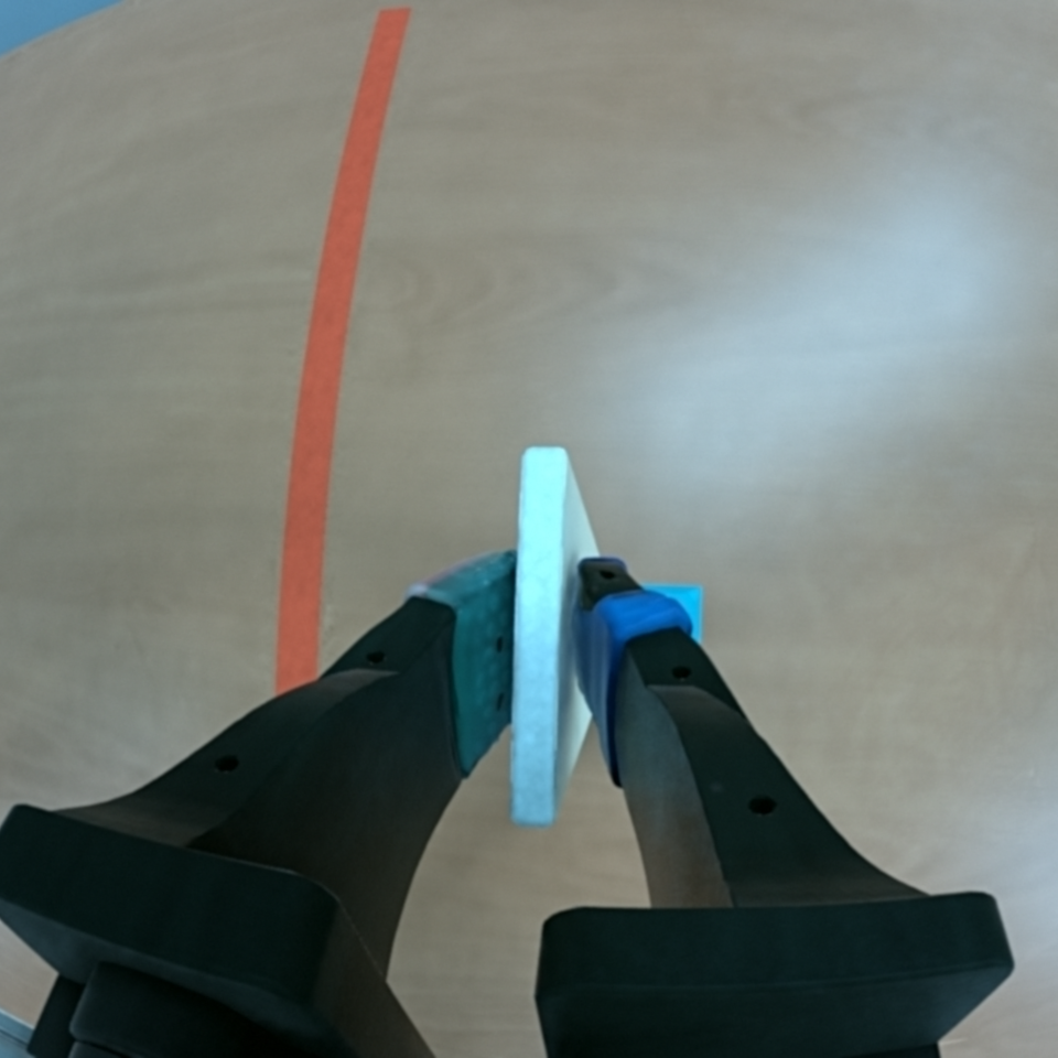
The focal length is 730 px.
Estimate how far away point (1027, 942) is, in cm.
24.8
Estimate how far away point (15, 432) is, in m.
0.316
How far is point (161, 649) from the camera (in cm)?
29.2
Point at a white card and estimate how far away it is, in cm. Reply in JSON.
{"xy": [551, 711], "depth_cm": 9.0}
